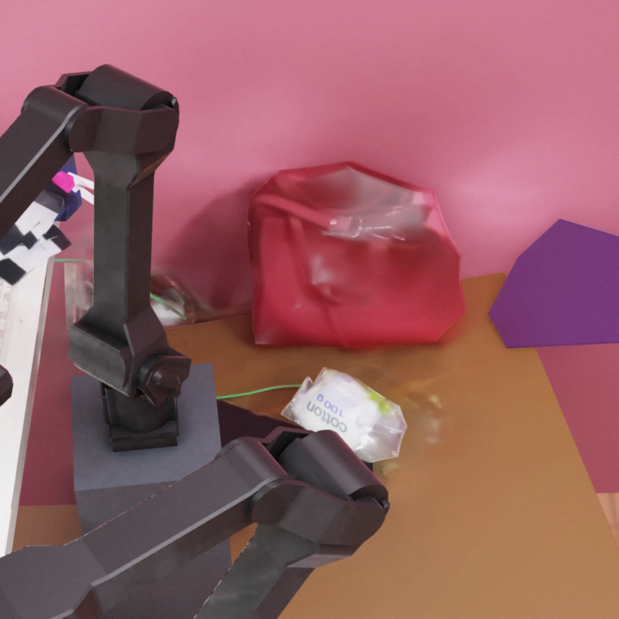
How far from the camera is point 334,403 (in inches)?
75.82

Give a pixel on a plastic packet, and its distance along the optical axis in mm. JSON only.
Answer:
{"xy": [322, 399], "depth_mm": 1937}

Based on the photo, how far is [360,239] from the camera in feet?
6.50

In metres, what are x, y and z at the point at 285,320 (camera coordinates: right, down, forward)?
(-0.028, 0.013, 2.039)

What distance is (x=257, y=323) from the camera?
6.791 feet

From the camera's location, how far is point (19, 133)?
4.330 feet

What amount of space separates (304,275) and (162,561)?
88.8cm

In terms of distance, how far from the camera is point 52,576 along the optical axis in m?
1.11

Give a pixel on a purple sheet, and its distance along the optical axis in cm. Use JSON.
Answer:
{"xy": [565, 307], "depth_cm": 208.2}

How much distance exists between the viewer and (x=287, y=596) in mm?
1263

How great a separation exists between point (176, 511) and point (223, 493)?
1.30 inches

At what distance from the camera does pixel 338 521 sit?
1.19 metres

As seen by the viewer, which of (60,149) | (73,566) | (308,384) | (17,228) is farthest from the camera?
(308,384)

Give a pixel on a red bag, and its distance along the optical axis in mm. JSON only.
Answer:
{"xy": [330, 238], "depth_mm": 1975}

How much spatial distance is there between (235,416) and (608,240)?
493 mm

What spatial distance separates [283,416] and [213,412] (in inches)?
11.22

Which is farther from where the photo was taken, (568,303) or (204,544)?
(568,303)

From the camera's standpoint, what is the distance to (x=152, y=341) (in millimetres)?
1550

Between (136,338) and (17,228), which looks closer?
(136,338)

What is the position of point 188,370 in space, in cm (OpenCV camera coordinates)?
(-11.1, 5.6, 161.3)
